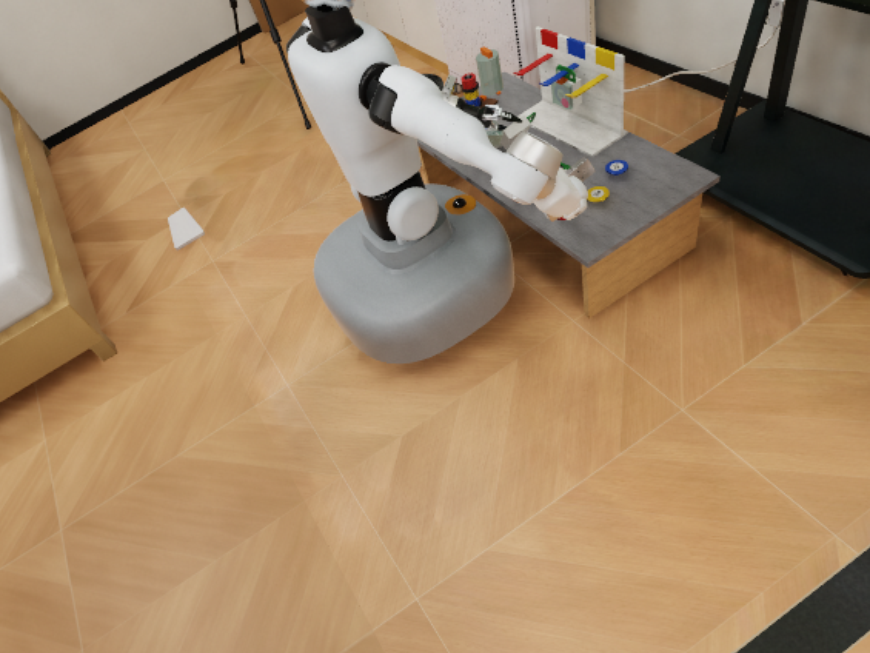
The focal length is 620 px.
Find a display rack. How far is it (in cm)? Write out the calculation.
Location: (604, 97)
Endpoints: (552, 138), (598, 46)
Size in the image = sqrt((598 - 552)^2 + (138 - 46)^2) = 103 px
Real size ≈ 28.7 cm
Depth = focal length * real size / size in the image = 620 * 28.7 / 103 = 172.8 cm
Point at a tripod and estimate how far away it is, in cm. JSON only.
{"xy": [265, 6], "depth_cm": 281.8}
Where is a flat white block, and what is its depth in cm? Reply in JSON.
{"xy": [182, 224], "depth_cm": 269.8}
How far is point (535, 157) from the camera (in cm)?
108.7
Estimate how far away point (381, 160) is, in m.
1.53
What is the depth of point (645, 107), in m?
2.32
